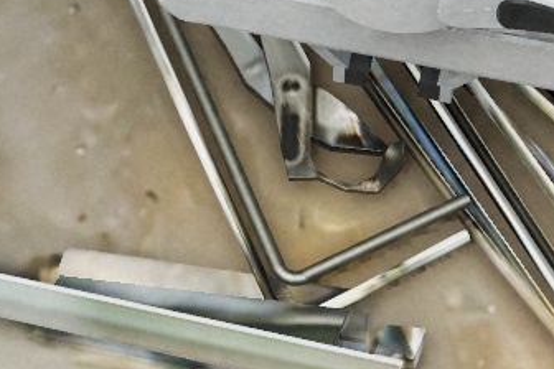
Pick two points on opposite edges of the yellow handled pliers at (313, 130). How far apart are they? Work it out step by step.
Real size ≈ 10.7 cm
Opposite edges: (217, 41), (380, 191)
Apparent size = √((380 − 217)² + (191 − 41)²) = 222 px
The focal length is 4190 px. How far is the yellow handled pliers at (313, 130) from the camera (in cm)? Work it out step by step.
Distance from the camera = focal length × real size ÷ apparent size = 4190 × 10.7 ÷ 222 = 202.0 cm
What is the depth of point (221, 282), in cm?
187.4
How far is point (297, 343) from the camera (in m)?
1.850
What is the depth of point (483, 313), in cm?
188.2
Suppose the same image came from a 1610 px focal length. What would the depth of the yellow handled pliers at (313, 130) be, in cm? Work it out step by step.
Distance from the camera = focal length × real size ÷ apparent size = 1610 × 10.7 ÷ 222 = 77.6 cm
